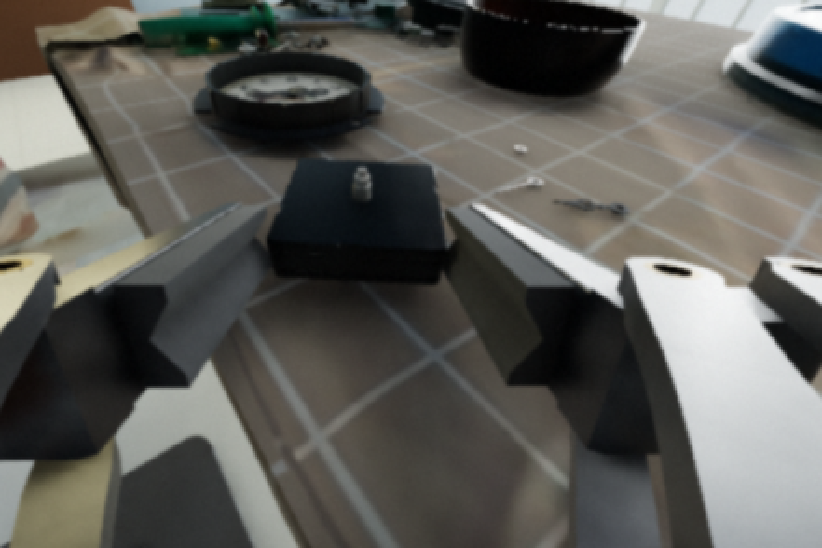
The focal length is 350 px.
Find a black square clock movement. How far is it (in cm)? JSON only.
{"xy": [312, 233], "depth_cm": 11.0}
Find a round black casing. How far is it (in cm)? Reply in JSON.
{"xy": [541, 64], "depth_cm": 25.0}
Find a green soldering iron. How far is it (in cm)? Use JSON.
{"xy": [220, 25], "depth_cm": 33.1}
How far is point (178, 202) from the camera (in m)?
0.164
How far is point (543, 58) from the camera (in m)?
0.247
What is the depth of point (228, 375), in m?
0.106
